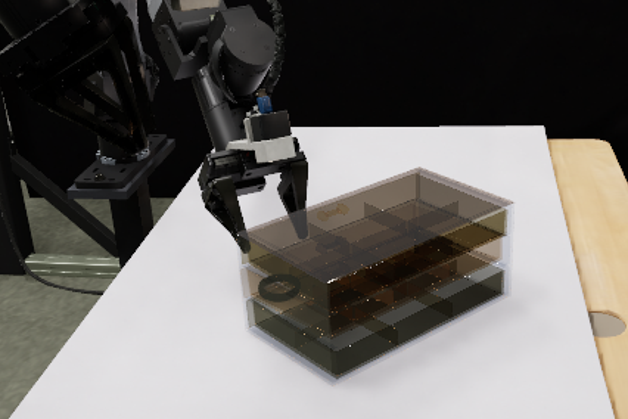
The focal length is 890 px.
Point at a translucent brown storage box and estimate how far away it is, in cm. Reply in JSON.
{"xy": [302, 264], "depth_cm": 76.0}
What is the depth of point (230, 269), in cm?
98.8
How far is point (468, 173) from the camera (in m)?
1.213
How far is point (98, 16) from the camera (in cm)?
54.3
